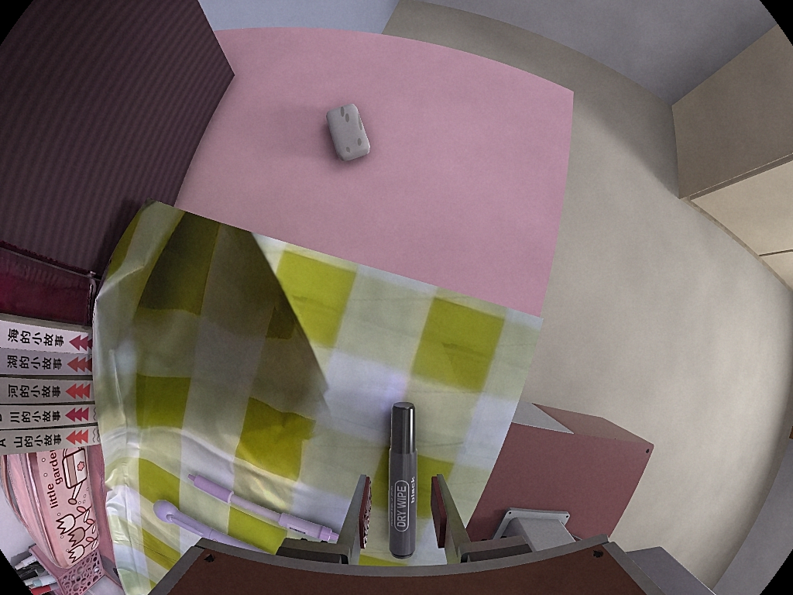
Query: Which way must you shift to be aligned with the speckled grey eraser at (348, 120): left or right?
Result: left
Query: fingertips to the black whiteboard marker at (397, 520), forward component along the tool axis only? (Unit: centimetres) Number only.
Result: 2.4
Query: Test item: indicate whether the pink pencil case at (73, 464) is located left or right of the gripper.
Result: left
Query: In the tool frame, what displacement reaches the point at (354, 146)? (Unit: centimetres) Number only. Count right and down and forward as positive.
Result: -3.2, -21.8, 2.8
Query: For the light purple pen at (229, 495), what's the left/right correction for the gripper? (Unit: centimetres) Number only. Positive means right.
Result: -13.6
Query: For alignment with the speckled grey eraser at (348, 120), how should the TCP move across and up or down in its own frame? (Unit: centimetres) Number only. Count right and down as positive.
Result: -3.7, -24.0
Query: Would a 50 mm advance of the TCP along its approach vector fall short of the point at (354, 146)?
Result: no
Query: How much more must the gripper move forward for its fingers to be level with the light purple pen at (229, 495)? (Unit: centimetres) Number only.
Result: 3.6
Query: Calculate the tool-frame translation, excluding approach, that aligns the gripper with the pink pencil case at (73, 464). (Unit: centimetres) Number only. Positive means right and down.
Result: -33.0, 5.5
